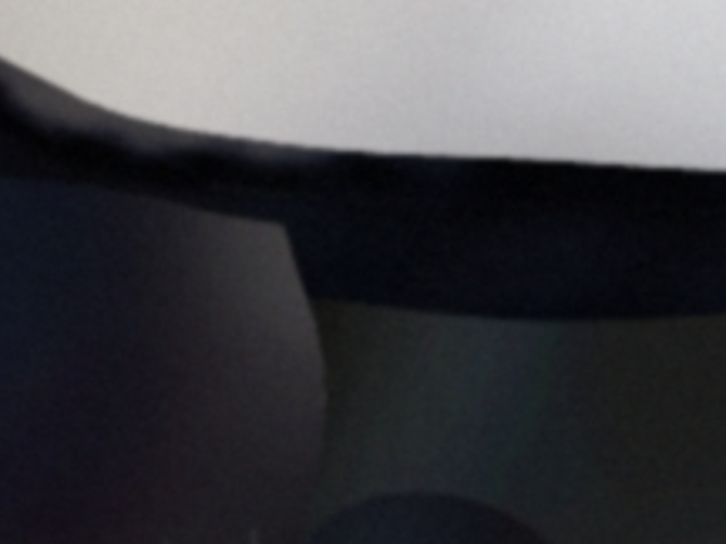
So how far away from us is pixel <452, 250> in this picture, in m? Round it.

0.18 m

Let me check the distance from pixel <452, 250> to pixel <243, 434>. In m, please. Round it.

0.08 m

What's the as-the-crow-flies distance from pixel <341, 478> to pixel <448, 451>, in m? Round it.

0.02 m

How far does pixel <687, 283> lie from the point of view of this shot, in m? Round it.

0.18 m

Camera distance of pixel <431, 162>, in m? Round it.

0.18 m

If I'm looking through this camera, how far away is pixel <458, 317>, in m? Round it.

0.18 m

